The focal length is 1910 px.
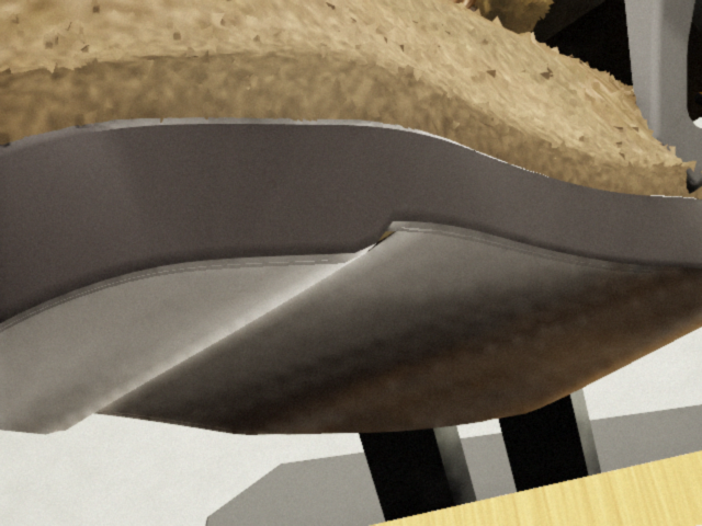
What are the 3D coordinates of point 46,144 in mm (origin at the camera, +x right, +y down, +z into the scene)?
(-44, -17, 274)

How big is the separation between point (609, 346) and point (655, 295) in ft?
0.110

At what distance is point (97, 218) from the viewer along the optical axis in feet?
0.893

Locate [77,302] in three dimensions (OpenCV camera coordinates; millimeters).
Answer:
(-39, 6, 275)

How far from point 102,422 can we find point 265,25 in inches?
79.97

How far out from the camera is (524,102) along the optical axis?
1.152 ft

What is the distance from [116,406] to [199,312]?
0.176 feet

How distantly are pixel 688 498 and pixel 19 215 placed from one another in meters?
0.584

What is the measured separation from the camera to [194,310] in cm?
29.5

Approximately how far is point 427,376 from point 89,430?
1.944 metres

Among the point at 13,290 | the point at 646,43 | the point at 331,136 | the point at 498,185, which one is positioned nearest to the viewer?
the point at 13,290

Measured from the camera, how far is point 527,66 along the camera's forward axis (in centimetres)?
36.3

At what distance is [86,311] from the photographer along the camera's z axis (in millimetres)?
279

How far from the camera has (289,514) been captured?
66.00 inches

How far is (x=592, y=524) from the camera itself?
814 millimetres

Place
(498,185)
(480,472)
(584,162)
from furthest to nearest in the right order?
(480,472) > (584,162) > (498,185)

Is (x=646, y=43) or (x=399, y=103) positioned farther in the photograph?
(x=646, y=43)

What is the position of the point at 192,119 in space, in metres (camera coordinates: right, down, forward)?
(-0.024, -0.021, 0.285)

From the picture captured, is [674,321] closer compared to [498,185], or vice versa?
[498,185]

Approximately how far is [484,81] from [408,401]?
82 mm

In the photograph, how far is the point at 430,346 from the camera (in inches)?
14.27

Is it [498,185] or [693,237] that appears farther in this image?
[693,237]

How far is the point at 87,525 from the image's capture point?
213.6 centimetres
